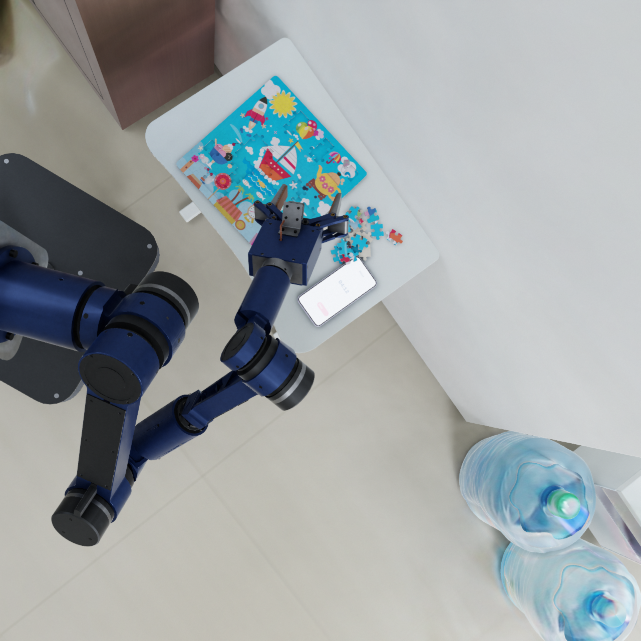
Which has the larger distance to the camera, the phone seen at x=325, y=302 or the large blue water bottle seen at x=503, y=475?
Answer: The large blue water bottle.
I'd like the distance from the camera to pixel x=496, y=170. A rough figure will do.
Answer: Roughly 1.3 m.
Could you check which is nearer to the camera, pixel x=420, y=370 or pixel x=419, y=275?
Answer: Pixel x=419, y=275.
